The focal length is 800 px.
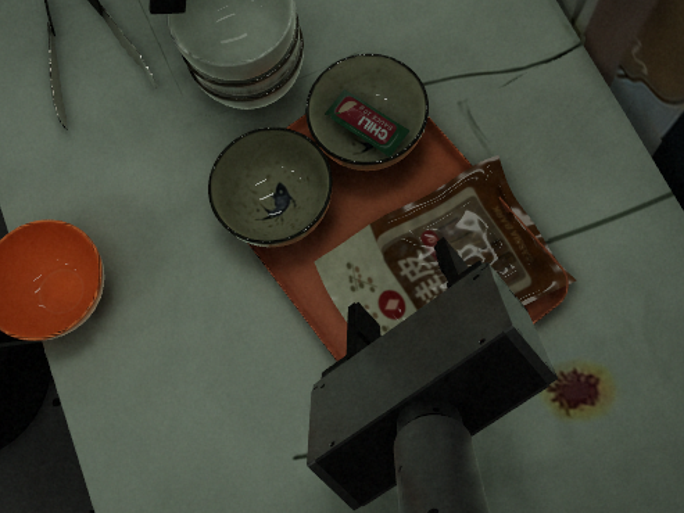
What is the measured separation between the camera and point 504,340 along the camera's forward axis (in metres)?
0.420

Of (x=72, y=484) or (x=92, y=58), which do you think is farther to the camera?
(x=72, y=484)

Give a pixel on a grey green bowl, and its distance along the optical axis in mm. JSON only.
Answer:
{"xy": [292, 186], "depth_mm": 781}

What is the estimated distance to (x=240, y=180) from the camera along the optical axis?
0.775 m

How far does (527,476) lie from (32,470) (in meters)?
0.771

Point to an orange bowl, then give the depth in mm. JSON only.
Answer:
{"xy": [61, 286], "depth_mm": 778}

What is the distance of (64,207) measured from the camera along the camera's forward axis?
2.644 feet

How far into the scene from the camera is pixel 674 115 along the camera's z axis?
0.721 m

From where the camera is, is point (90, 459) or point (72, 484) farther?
point (72, 484)

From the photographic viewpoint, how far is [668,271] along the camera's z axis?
0.737 metres

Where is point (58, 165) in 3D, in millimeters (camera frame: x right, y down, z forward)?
(-289, -93, 820)

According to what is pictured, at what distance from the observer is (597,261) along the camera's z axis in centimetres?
74.5

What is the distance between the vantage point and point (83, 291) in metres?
0.773

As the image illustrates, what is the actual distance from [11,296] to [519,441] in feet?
1.608

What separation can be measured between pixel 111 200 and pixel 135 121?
0.088 m

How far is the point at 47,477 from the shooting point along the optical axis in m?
1.149

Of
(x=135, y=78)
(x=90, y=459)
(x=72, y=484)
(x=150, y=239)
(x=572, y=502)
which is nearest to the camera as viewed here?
(x=572, y=502)

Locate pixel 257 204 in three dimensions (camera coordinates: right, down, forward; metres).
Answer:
(-0.082, -0.051, 0.779)

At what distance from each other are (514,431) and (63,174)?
510mm
